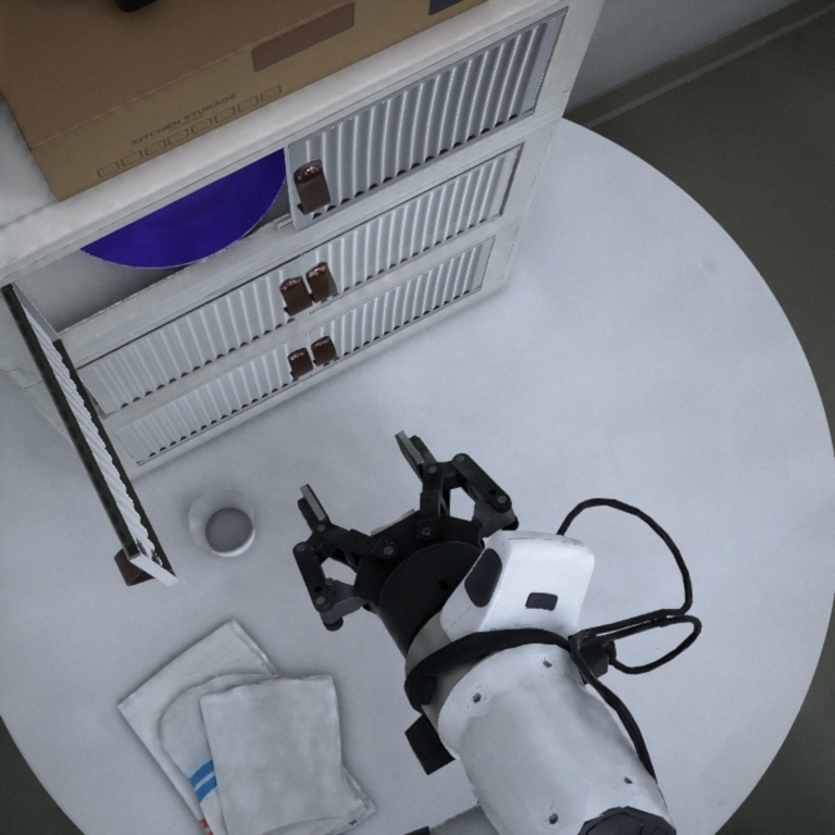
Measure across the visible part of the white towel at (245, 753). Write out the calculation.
Actual span ≈ 16.3 cm
Endpoints: (178, 767), (340, 735)
Apparent span = √((340 - 178)² + (767 - 735)²) = 165 px
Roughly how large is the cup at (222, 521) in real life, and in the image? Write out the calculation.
Actual span ≈ 6.7 cm
Endpoints: (222, 487), (222, 555)
Apparent span = 555 - 487 = 68 px
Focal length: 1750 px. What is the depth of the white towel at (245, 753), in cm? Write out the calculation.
Depth = focal length · actual span / apparent span = 1750 · 16.3 / 165 = 172.9 cm
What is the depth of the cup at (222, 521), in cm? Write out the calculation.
Depth = focal length · actual span / apparent span = 1750 · 6.7 / 68 = 172.4 cm
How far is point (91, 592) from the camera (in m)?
1.785
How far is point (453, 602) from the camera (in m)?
0.977
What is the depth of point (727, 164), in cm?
267.0
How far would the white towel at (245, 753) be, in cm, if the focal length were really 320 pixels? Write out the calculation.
Depth = focal length · actual span / apparent span = 320 · 16.3 / 165 = 31.6 cm
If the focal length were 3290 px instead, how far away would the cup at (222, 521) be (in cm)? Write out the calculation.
Depth = focal length · actual span / apparent span = 3290 · 6.7 / 68 = 324.2 cm
